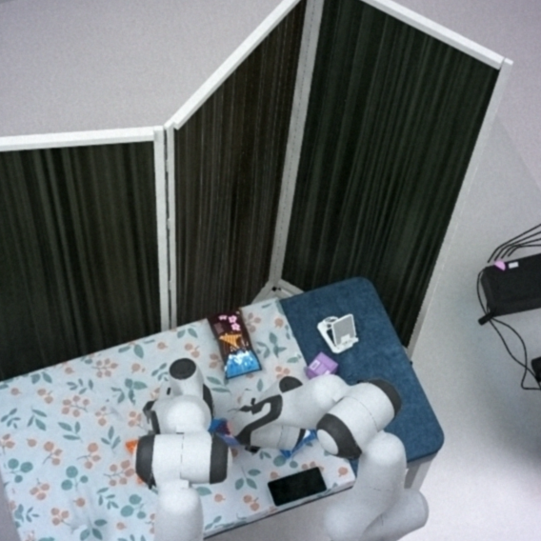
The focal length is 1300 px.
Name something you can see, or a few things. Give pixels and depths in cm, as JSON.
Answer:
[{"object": "black smartphone", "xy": [305, 488], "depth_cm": 350.5}, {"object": "white phone stand", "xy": [345, 334], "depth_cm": 370.3}]

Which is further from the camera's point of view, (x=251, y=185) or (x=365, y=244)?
(x=365, y=244)

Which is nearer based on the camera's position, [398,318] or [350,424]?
[350,424]

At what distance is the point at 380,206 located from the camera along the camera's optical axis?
388.3 cm

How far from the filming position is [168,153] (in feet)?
9.998

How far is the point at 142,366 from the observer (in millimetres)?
3671

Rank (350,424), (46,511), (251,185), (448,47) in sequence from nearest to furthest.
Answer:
(350,424) → (448,47) → (46,511) → (251,185)

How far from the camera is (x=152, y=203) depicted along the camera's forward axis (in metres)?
3.232

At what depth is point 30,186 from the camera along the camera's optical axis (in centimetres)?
310.3

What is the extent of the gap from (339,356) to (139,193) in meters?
0.865

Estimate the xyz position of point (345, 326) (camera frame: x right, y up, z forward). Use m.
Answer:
(0.212, -0.158, 3.687)

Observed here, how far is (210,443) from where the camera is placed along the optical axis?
2.876 metres

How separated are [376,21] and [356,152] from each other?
56.4 cm

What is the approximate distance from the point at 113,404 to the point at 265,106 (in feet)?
3.024

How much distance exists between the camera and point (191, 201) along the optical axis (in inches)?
133.98

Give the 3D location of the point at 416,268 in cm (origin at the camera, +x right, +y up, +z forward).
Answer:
(45.4, 0.7, 403.6)

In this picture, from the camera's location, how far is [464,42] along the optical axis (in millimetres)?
3134

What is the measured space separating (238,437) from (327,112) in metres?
0.997
